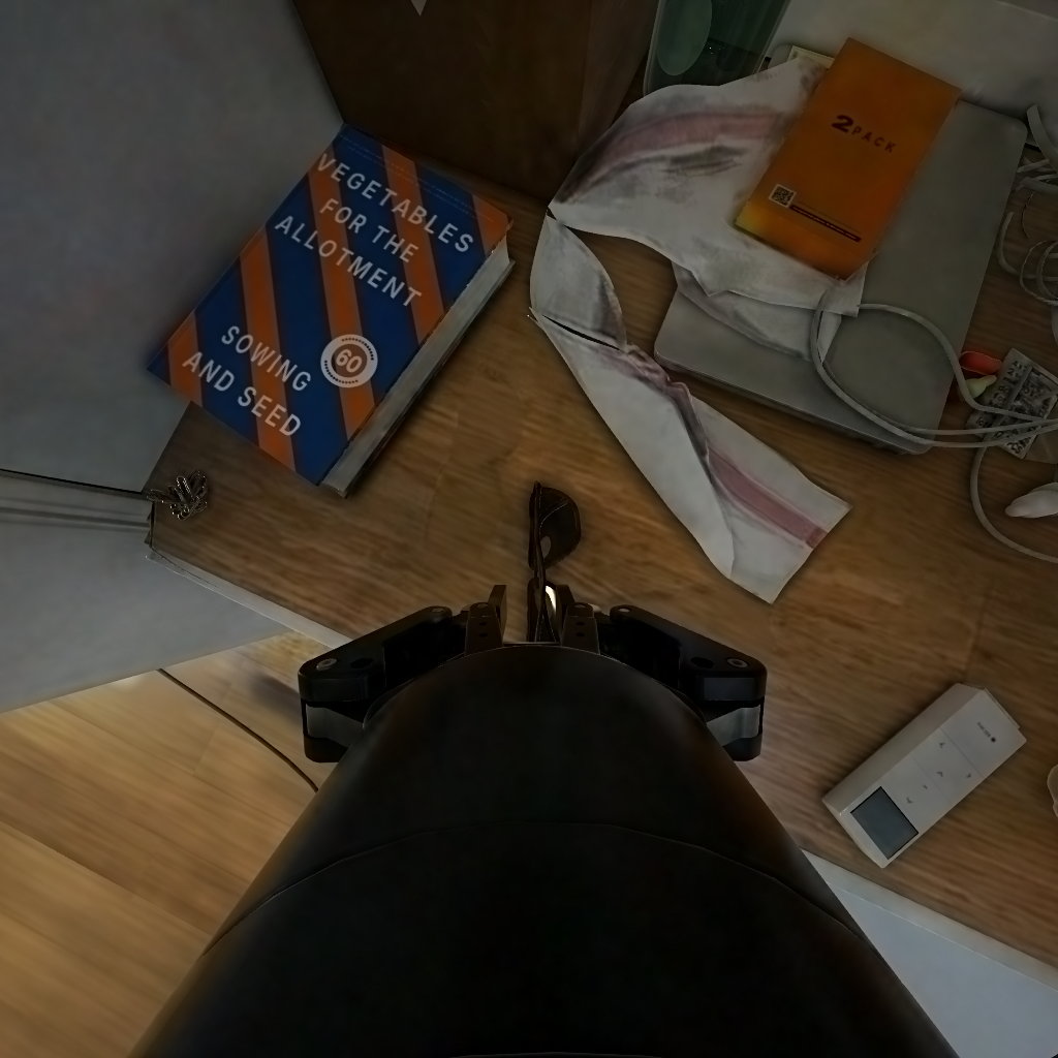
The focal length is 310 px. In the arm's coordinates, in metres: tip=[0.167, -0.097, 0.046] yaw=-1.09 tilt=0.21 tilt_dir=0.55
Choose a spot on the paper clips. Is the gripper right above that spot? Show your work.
Paper clips: pixel (188, 499)
Where the gripper would land: (531, 593)
Gap right in the picture ≈ -0.264 m
Gap up in the picture ≈ 0.071 m
Picture right, in the arm's axes = (cos(yaw), sin(yaw)) = (cos(-1.09), sin(-1.09)) = (0.462, -0.887)
Picture up, in the arm's axes = (-sin(yaw), cos(yaw)) = (0.887, 0.462)
Move = gap right · picture right + gap up · picture up = -0.264 · (0.462, -0.887) + 0.071 · (0.887, 0.462) = (-0.059, 0.267) m
Target = tip + move = (0.167, -0.097) + (-0.059, 0.267) = (0.108, 0.170) m
Length of the move = √((-0.059)² + 0.267²) = 0.273 m
Lined up (within 0.02 m)? 0.273 ≥ 0.02, so no
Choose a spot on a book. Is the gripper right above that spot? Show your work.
Book: pixel (381, 235)
Where the gripper would land: (531, 593)
Gap right in the picture ≈ -0.107 m
Gap up in the picture ≈ 0.256 m
Picture right, in the arm's axes = (cos(yaw), sin(yaw)) = (cos(-1.09), sin(-1.09)) = (0.462, -0.887)
Picture up, in the arm's axes = (-sin(yaw), cos(yaw)) = (0.887, 0.462)
Move = gap right · picture right + gap up · picture up = -0.107 · (0.462, -0.887) + 0.256 · (0.887, 0.462) = (0.178, 0.213) m
Target = tip + move = (0.167, -0.097) + (0.178, 0.213) = (0.345, 0.116) m
Length of the move = √(0.178² + 0.213²) = 0.278 m
Lined up (within 0.02 m)? 0.278 ≥ 0.02, so no
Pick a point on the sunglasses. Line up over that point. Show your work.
Sunglasses: pixel (561, 519)
Where the gripper would land: (531, 593)
Gap right in the picture ≈ 0.024 m
Gap up in the picture ≈ 0.056 m
Picture right, in the arm's axes = (cos(yaw), sin(yaw)) = (cos(-1.09), sin(-1.09)) = (0.462, -0.887)
Picture up, in the arm's axes = (-sin(yaw), cos(yaw)) = (0.887, 0.462)
Move = gap right · picture right + gap up · picture up = 0.024 · (0.462, -0.887) + 0.056 · (0.887, 0.462) = (0.061, 0.005) m
Target = tip + move = (0.167, -0.097) + (0.061, 0.005) = (0.228, -0.092) m
Length of the move = √(0.061² + 0.005²) = 0.061 m
Lined up to begin with (within 0.02 m)? 0.061 ≥ 0.02, so no
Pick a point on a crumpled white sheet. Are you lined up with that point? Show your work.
Crumpled white sheet: pixel (739, 508)
Where the gripper would land: (531, 593)
Gap right in the picture ≈ 0.150 m
Gap up in the picture ≈ 0.062 m
Picture right, in the arm's axes = (cos(yaw), sin(yaw)) = (cos(-1.09), sin(-1.09)) = (0.462, -0.887)
Picture up, in the arm's axes = (-sin(yaw), cos(yaw)) = (0.887, 0.462)
Move = gap right · picture right + gap up · picture up = 0.150 · (0.462, -0.887) + 0.062 · (0.887, 0.462) = (0.124, -0.104) m
Target = tip + move = (0.167, -0.097) + (0.124, -0.104) = (0.291, -0.201) m
Length of the move = √(0.124² + (-0.104)²) = 0.162 m
Lined up (within 0.02 m)? 0.162 ≥ 0.02, so no
